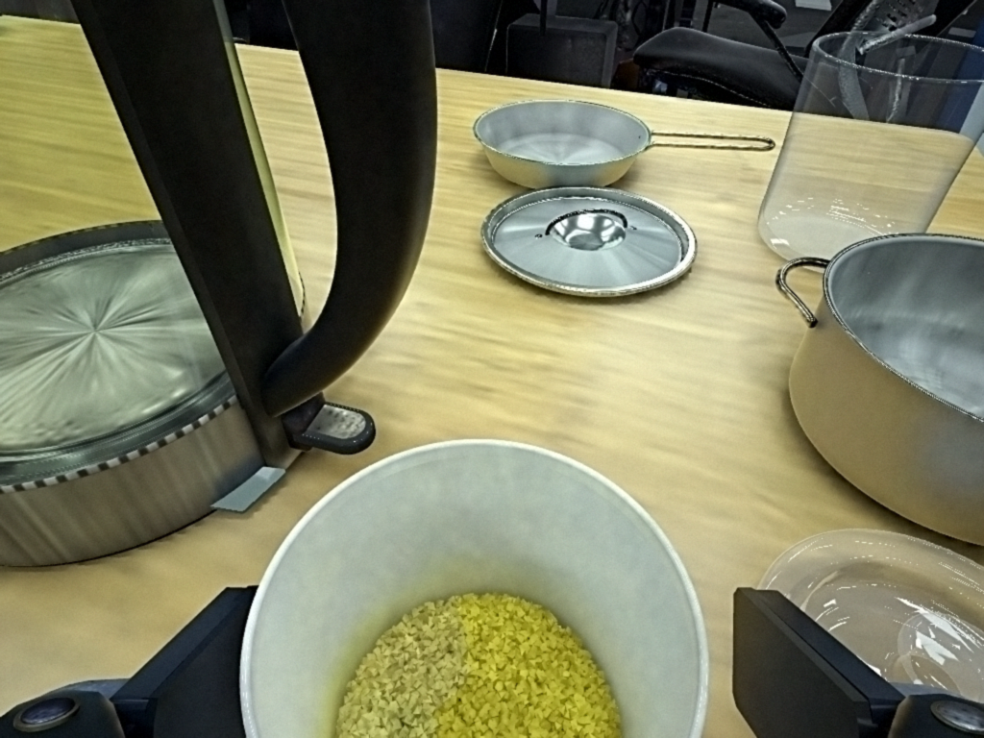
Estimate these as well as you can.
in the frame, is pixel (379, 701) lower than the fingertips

Yes.

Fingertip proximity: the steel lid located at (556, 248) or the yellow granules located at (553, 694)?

Go with the yellow granules.

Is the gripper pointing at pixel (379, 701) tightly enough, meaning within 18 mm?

no

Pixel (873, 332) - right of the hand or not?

yes

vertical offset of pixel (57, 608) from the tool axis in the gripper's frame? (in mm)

It's 25 mm down.

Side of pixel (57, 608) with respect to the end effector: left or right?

Left for pixel (57, 608).

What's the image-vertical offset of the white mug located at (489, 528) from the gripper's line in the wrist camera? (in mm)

12 mm up in the tool frame.

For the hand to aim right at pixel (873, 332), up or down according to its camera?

Go up.

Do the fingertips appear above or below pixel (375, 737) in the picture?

The fingertips appear above pixel (375, 737) in the picture.

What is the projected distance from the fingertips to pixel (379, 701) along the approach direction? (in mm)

I'd say 13 mm.

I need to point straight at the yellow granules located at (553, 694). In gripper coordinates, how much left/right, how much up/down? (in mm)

Shift 13 mm right and 27 mm down.

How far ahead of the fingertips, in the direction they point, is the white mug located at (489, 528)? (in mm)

Around 16 mm to go.

